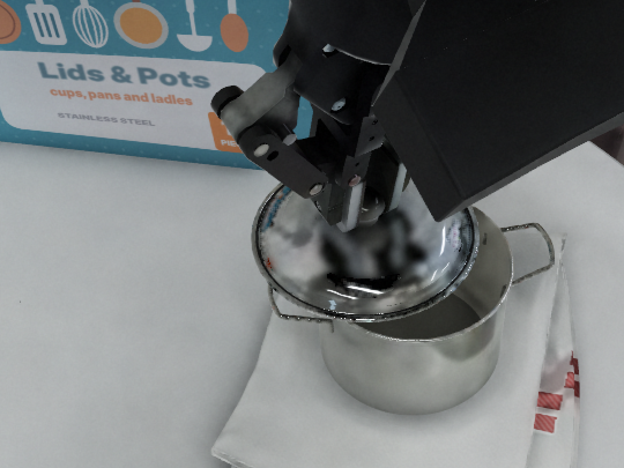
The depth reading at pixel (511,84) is 26 centimetres.
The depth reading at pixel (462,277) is 45 centimetres.
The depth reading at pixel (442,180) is 26 centimetres.
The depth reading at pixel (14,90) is 65 centimetres.
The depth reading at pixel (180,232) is 62 centimetres.
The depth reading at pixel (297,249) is 45 centimetres.
